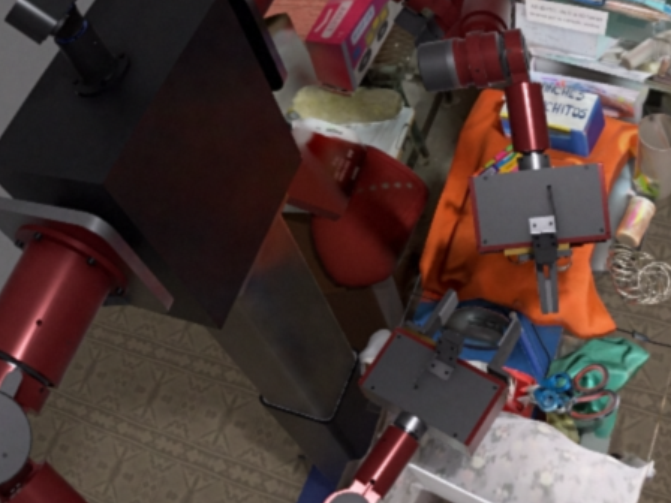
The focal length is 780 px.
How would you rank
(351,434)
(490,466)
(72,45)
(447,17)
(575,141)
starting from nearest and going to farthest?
1. (72,45)
2. (490,466)
3. (447,17)
4. (575,141)
5. (351,434)

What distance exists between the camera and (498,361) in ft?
2.83

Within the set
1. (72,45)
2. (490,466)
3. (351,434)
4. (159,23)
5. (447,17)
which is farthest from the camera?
(351,434)

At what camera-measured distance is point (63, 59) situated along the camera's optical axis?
0.86 metres

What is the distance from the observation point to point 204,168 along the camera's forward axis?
2.895ft

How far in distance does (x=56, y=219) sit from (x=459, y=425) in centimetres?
47.5

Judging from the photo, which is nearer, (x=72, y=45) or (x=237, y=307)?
(x=72, y=45)

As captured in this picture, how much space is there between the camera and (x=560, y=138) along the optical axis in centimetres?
125.5

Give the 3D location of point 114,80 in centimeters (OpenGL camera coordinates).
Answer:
(-23.1, 18.6, -79.7)

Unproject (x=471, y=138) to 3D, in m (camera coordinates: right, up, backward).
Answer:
(0.246, 0.205, -1.395)

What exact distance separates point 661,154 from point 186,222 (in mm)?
742

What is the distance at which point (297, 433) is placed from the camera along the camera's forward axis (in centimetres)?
159.0

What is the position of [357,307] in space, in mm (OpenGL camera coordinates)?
(55, -141, -1967)

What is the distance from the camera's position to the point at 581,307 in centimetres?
114.4

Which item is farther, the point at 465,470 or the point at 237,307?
the point at 237,307

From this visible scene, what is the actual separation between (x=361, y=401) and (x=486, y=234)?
2.600 ft

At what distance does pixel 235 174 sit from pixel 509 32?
36.8 centimetres

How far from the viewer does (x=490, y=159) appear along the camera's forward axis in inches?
52.33

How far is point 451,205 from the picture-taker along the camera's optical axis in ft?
4.37

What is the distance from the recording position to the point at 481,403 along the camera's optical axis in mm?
832

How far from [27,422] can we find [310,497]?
1554 millimetres

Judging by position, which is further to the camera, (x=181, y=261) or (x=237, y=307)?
(x=237, y=307)

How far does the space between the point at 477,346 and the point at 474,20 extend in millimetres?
502
